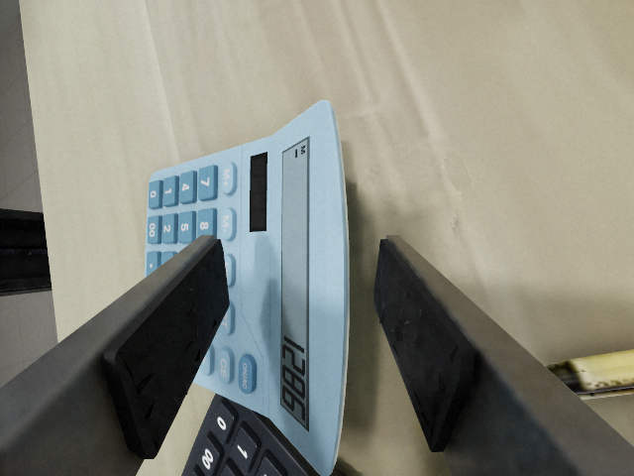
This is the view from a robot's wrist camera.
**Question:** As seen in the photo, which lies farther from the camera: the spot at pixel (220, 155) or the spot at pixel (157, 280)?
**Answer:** spot at pixel (220, 155)

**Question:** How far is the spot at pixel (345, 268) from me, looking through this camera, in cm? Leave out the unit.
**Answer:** 7.2

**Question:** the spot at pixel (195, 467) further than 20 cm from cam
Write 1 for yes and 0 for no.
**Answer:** 0

